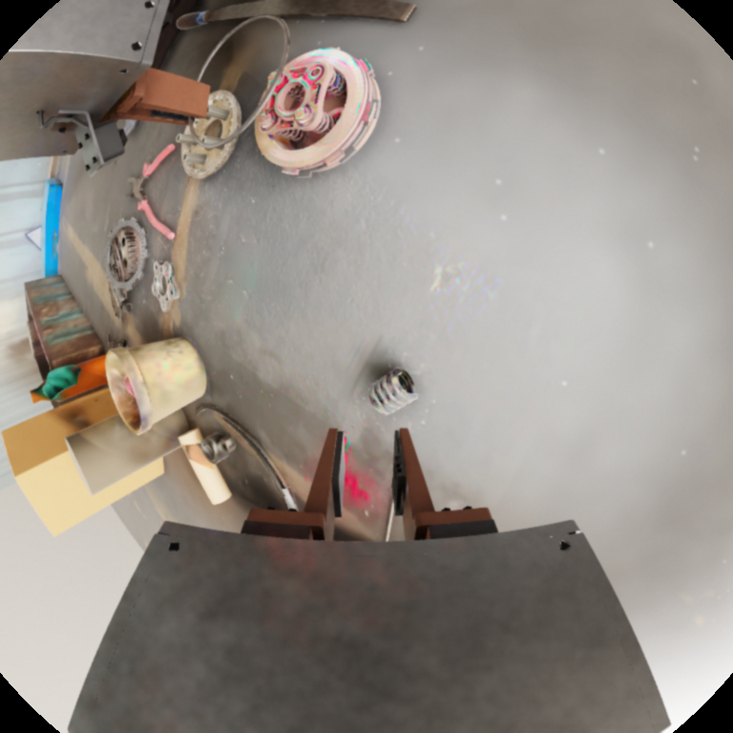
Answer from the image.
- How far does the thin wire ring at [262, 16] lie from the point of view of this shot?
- About 4.3 inches.
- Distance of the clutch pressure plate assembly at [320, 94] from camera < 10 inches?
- Yes.
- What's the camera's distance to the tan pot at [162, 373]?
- About 12.9 inches.
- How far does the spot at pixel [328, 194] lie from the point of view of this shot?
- About 9.5 inches.
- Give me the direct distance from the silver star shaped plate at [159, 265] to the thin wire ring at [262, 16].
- About 13.8 inches.
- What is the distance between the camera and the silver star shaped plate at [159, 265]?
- About 14.7 inches.
